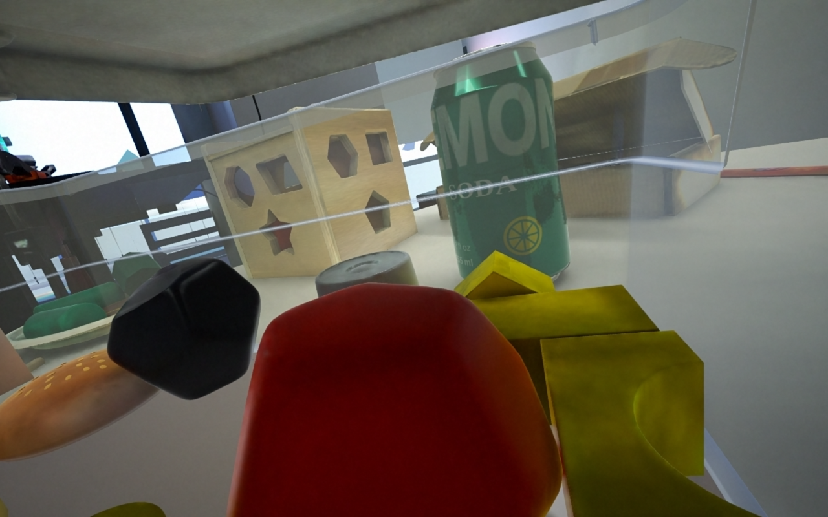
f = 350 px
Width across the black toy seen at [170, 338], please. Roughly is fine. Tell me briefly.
6 centimetres, roughly.
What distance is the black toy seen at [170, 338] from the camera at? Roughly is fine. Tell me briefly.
Depth: 13 centimetres.
